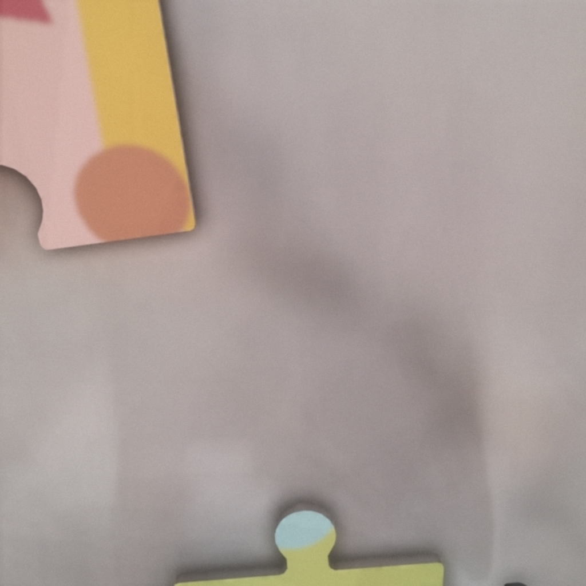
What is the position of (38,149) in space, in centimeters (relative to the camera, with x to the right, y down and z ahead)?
(-3.4, -1.9, 8.1)

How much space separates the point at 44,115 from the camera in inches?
3.14

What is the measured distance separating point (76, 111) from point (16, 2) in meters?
0.014

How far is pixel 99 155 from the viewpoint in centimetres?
8.2

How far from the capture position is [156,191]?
8.4cm

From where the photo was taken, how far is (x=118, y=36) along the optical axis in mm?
78

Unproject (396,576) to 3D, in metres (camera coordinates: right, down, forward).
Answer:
(0.018, 0.049, 0.104)

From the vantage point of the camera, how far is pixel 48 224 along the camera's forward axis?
0.084 meters

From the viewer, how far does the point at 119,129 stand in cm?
8.1

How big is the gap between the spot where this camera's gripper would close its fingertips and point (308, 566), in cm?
0.8

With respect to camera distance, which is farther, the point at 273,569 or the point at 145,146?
the point at 273,569

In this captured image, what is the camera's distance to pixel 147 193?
0.275 ft

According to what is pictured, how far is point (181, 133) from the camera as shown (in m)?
0.084

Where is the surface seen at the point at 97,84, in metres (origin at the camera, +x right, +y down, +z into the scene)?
(-0.026, -0.027, 0.079)

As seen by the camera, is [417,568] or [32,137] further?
[417,568]

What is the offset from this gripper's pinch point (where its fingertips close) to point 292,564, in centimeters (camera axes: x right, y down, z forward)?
(-0.2, -0.9, 0.2)

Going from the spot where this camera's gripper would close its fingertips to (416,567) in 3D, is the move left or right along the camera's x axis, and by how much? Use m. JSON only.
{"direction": "right", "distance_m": 0.019}

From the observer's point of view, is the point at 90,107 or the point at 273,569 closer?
the point at 90,107

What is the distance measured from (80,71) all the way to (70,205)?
1.8cm

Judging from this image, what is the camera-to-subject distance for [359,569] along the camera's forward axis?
103 mm

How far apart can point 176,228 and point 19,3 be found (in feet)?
0.111
